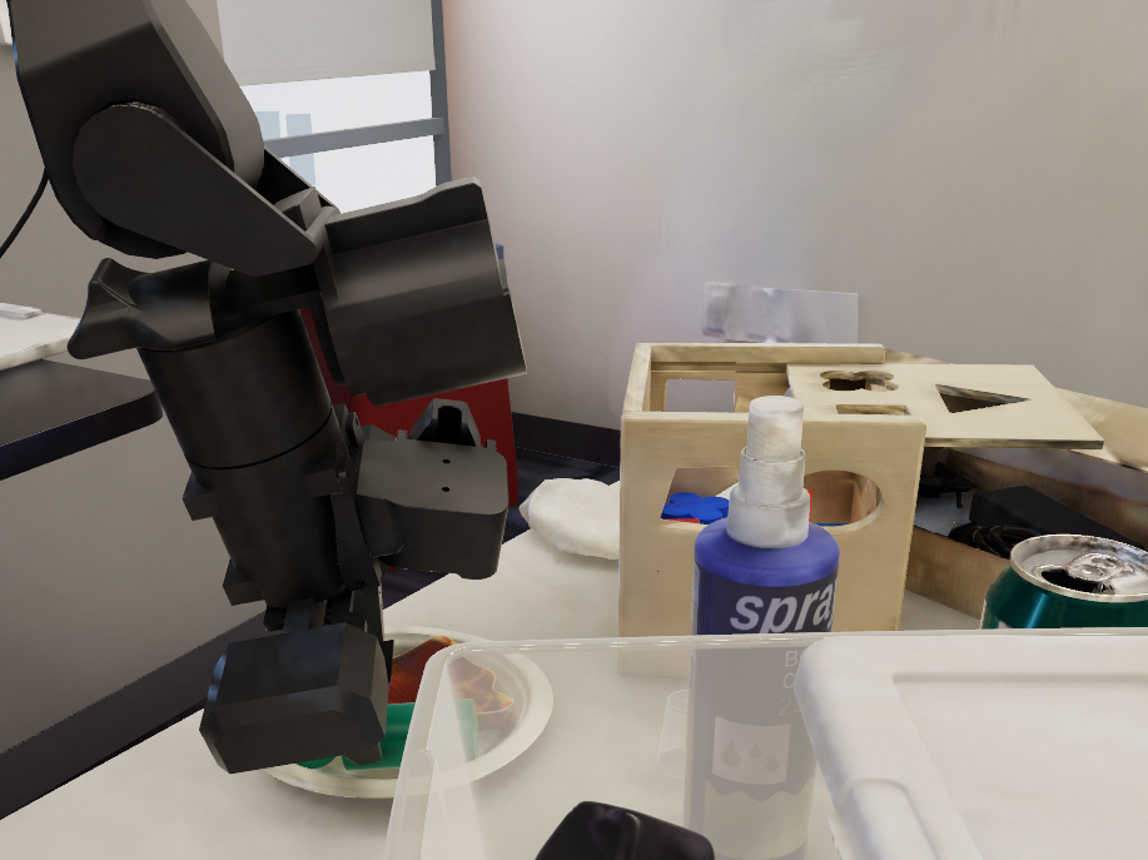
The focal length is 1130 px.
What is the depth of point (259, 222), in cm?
34.4
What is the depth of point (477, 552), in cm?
42.6
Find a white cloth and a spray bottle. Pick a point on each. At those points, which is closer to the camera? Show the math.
White cloth: pixel (568, 512), depth ≈ 74.6 cm
Spray bottle: pixel (739, 582), depth ≈ 38.7 cm
Compare the depths: 38.7 < 74.6
Closer: spray bottle
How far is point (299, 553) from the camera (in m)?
0.42
